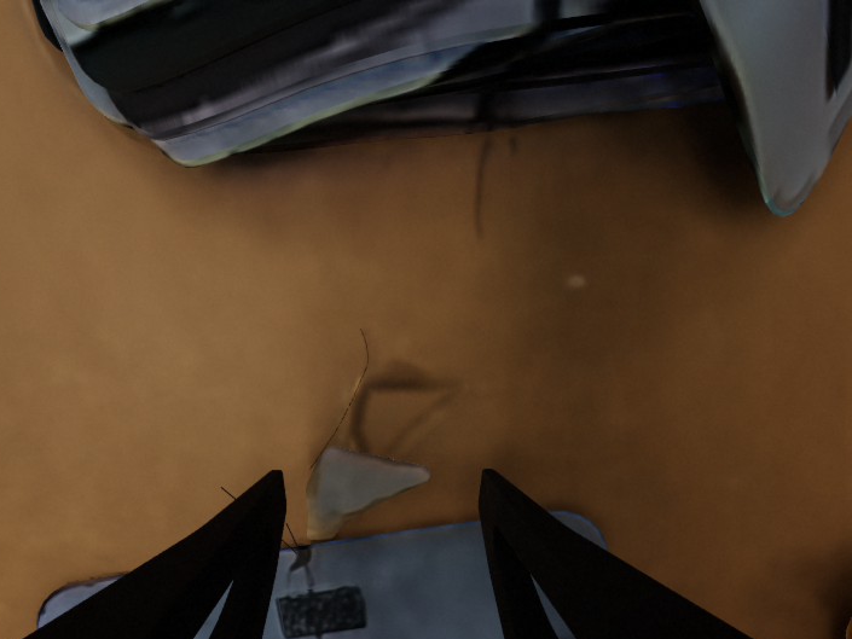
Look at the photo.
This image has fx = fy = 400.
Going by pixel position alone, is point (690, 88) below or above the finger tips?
above
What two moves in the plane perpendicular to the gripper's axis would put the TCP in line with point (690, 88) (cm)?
right by 8.9 centimeters / up by 10.3 centimeters
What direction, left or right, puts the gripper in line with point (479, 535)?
right
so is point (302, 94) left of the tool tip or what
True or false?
true
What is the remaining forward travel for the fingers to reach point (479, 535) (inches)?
0.3 inches
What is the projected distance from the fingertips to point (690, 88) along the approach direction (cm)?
4.6 centimeters
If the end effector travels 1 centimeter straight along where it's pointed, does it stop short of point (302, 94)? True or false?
true
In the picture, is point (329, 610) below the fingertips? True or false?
true
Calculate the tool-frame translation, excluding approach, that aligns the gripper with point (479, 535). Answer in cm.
right by 3.2 centimeters / down by 3.0 centimeters
